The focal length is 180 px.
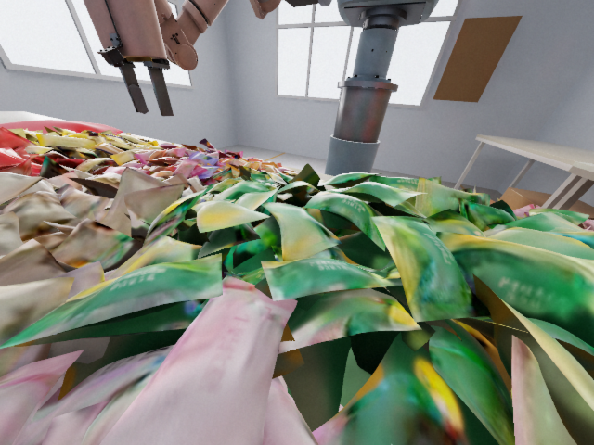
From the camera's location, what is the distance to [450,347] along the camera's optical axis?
2.84 inches

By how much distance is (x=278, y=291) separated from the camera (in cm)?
8.0

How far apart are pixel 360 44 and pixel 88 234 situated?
2.369 feet

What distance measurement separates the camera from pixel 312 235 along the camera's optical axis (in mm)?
130

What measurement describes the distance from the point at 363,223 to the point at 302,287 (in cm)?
7.6

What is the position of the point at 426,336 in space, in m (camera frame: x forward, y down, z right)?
(0.079, 0.049, 0.056)

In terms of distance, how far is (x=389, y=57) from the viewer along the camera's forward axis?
51.6 centimetres

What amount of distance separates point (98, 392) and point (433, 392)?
0.411 feet

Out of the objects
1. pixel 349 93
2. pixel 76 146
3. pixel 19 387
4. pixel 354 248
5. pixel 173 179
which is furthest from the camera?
pixel 349 93

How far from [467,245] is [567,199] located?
1900 millimetres

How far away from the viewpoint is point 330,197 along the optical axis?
0.151 meters

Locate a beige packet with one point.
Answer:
(7, 191)

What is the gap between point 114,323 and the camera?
75 mm

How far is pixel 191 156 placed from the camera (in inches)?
16.17

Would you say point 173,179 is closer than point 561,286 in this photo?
No

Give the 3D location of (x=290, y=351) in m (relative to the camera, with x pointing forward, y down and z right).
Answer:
(0.078, 0.055, -0.003)

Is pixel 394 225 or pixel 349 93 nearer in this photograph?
pixel 394 225

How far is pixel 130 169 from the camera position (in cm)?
17.8
